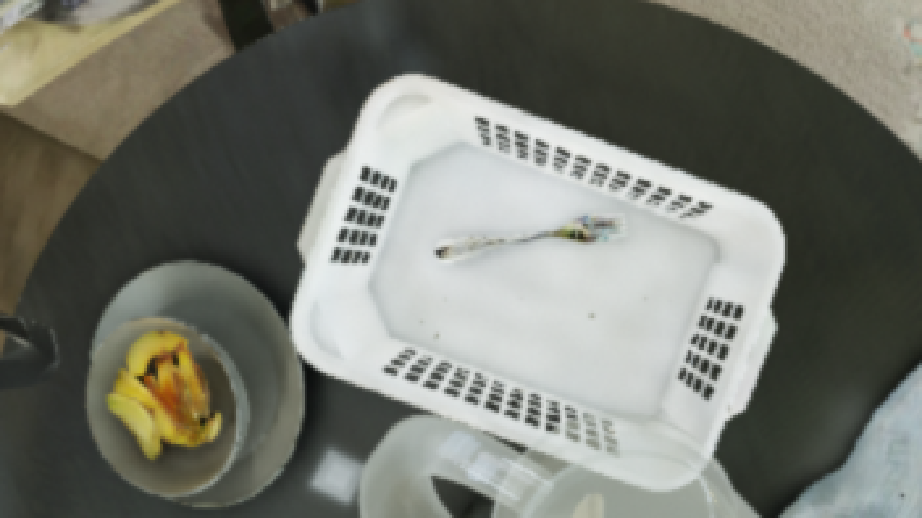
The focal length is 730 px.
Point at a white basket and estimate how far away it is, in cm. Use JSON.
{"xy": [547, 311], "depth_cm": 55.7}
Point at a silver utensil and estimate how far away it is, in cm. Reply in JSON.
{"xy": [474, 245], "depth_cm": 54.8}
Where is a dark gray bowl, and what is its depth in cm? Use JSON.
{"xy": [119, 440], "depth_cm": 51.4}
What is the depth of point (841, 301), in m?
0.557
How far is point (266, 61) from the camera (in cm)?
55.0
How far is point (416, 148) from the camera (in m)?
0.520
